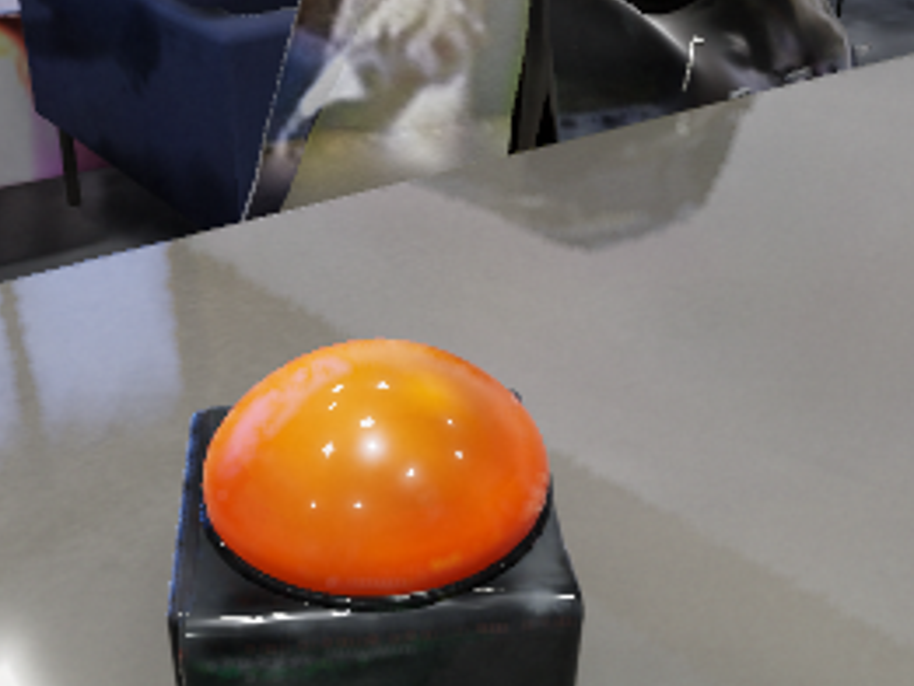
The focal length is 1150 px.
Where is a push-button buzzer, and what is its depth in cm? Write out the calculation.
Pixel: (369, 607)
Opposite edges: (175, 559), (577, 583)
Span in the image = √((577 − 175)² + (583 − 559)²) = 403 px
Real span ≈ 10.1 cm
Distance from the camera = focal length × real span ÷ span in the image = 1150 × 10.1 ÷ 403 = 28.8 cm
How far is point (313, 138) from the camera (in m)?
0.905
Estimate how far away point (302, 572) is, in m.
0.274
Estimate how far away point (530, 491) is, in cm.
29.7
